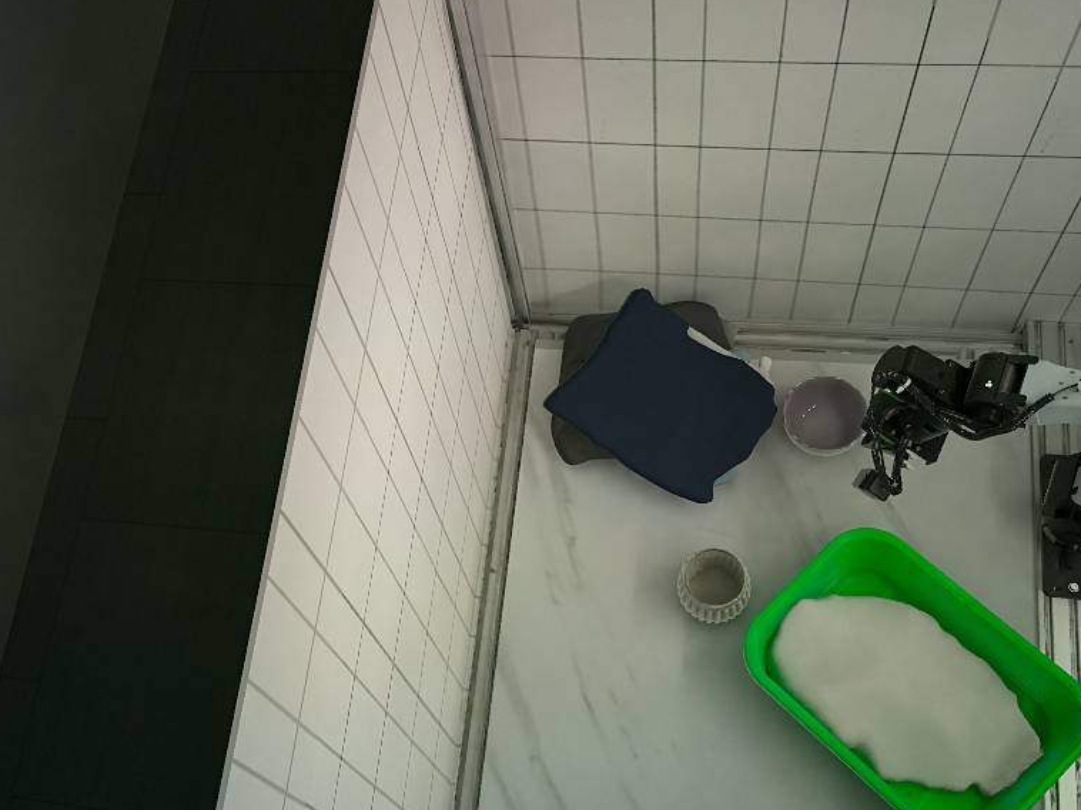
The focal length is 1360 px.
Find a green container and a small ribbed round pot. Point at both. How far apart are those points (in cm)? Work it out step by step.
Green container: pixel (873, 571), depth ≈ 181.9 cm
Small ribbed round pot: pixel (726, 589), depth ≈ 185.7 cm
Gap across the image ≈ 18.9 cm
Depth gap = 185.7 − 181.9 = 3.8 cm
Distance = √(gap across the image² + depth gap²) = √(18.9² + 3.8²) = 19.3 cm
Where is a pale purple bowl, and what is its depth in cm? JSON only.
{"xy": [815, 401], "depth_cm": 193.3}
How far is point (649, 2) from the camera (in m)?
1.436
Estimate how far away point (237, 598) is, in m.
2.827
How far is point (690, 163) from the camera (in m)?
1.700
